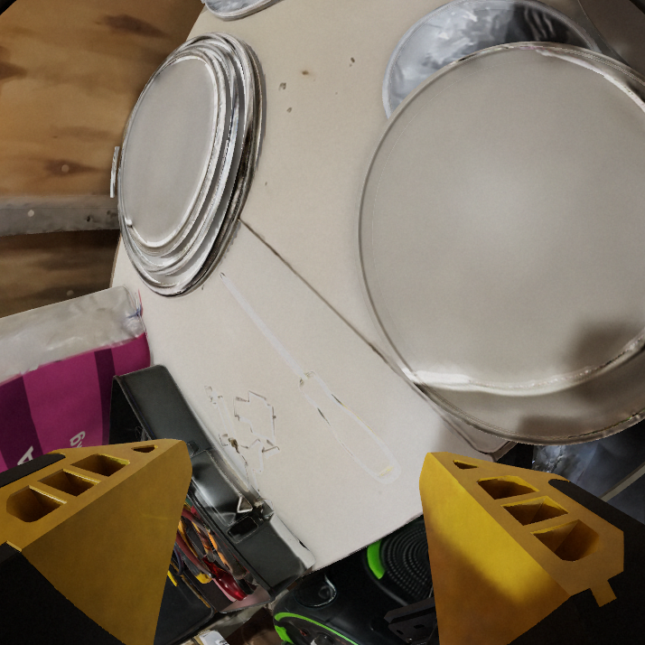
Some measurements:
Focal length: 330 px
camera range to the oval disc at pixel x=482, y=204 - 7.0 inches.
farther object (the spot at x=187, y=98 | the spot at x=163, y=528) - The spot at x=187, y=98.
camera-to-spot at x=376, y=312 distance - 9.2 inches.
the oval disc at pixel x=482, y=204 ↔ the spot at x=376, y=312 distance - 4.1 inches.
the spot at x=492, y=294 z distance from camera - 7.3 inches.
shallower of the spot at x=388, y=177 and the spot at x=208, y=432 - The spot at x=388, y=177.
